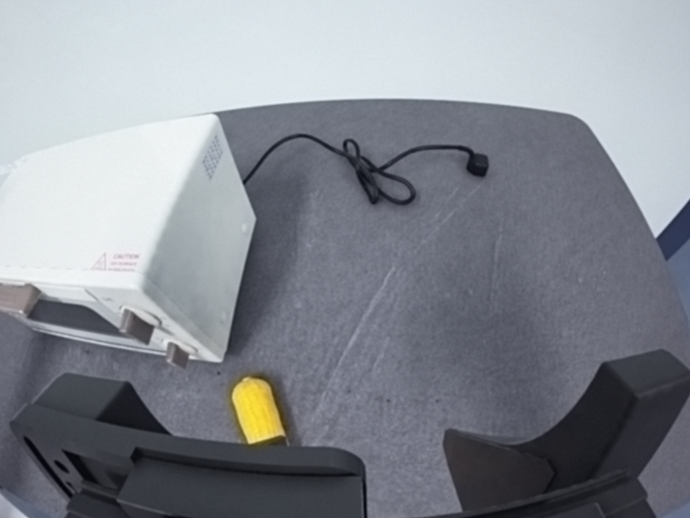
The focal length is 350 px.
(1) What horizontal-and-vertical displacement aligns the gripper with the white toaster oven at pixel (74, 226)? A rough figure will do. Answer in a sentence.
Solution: Centering the claw on the white toaster oven means moving it 10 inches left and 3 inches up.
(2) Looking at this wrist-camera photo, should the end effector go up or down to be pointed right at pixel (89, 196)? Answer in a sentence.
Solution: Per the wrist feed, pointing the jaws at pixel (89, 196) needs a move up.
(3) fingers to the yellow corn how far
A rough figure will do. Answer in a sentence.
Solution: The distance separating the yellow corn from the fingertips is 8 inches.
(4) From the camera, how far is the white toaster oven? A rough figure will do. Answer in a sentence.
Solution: The distance between the lens and the white toaster oven is 10 inches.
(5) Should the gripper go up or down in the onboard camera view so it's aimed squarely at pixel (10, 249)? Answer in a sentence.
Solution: In the gripper's camera frame, the direction toward pixel (10, 249) is up.
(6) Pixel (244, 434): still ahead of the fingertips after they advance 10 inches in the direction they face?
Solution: No.
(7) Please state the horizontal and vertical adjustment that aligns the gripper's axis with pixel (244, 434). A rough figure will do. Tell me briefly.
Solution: Shift 5 inches left and 7 inches down.
